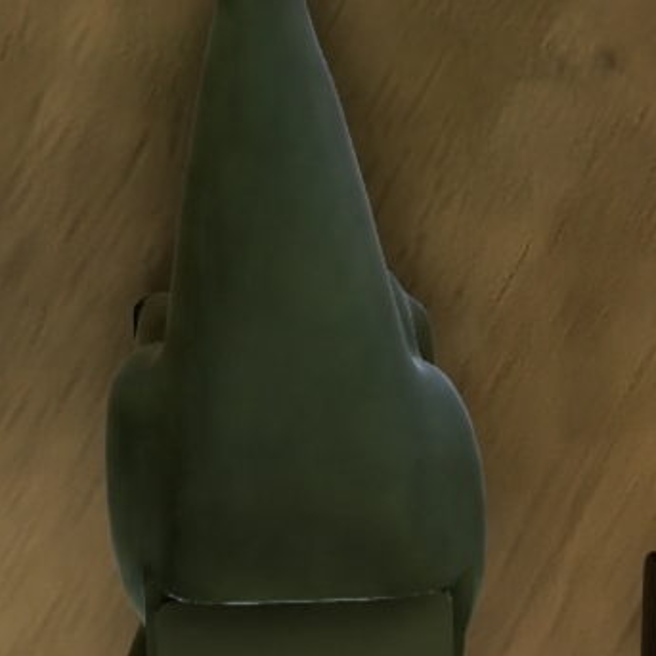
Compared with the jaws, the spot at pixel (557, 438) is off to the right.
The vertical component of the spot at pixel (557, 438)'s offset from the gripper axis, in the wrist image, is 1.2 cm up.
